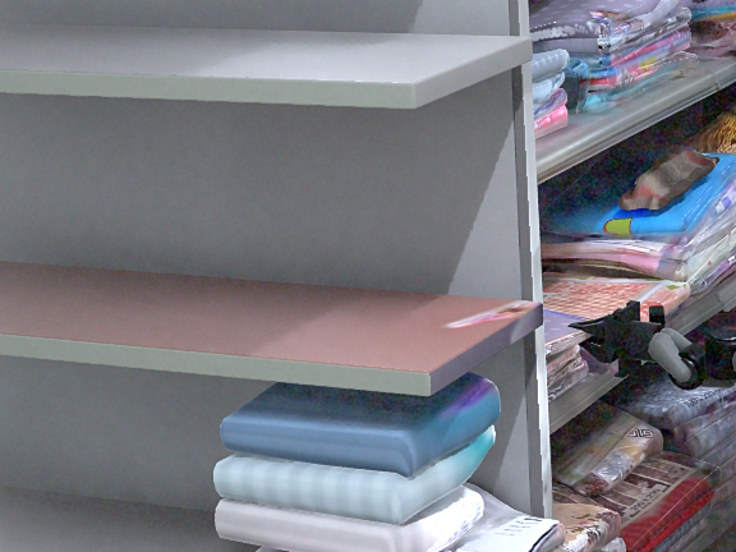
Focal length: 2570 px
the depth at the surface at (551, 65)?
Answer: The surface at (551, 65) appears at a camera distance of 12.4 feet.
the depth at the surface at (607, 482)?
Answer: The surface at (607, 482) appears at a camera distance of 13.2 feet.
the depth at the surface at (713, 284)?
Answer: The surface at (713, 284) appears at a camera distance of 14.3 feet.
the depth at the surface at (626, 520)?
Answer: The surface at (626, 520) appears at a camera distance of 13.0 feet.
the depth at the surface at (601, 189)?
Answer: The surface at (601, 189) appears at a camera distance of 14.3 feet.
